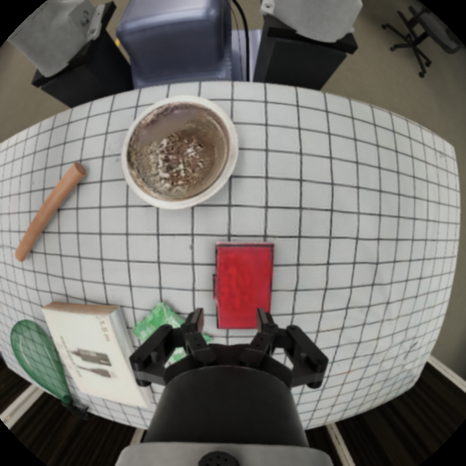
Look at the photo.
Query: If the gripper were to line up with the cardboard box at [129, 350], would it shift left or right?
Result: left
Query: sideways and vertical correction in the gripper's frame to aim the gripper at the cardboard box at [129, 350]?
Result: left by 6.4 inches / down by 4.0 inches
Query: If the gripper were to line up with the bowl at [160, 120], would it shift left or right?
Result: left
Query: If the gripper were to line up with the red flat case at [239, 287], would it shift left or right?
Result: right
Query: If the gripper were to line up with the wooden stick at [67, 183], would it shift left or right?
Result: left
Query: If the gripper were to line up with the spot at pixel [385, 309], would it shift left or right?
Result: right
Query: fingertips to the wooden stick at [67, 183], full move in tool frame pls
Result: left by 9.4 inches / up by 6.3 inches / forward by 1.2 inches
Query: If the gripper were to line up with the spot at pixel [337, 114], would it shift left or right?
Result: right
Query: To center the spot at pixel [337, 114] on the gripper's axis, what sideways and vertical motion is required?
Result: right by 6.4 inches / up by 10.5 inches
